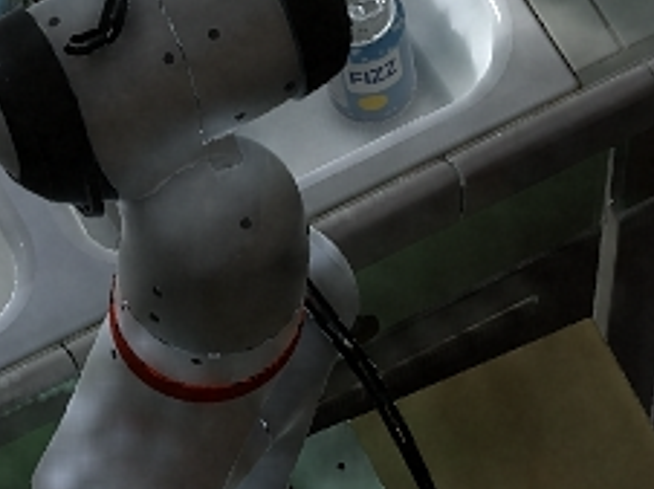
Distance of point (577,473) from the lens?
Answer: 10.3 ft
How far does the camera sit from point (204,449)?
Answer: 8.7 ft
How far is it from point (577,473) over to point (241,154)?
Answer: 2.4 ft
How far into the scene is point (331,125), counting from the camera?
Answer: 10.7 ft
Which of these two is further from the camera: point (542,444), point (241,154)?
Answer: point (542,444)
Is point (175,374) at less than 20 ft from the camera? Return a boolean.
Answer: true
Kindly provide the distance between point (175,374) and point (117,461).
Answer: 0.3 ft
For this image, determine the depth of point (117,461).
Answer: 8.7 ft
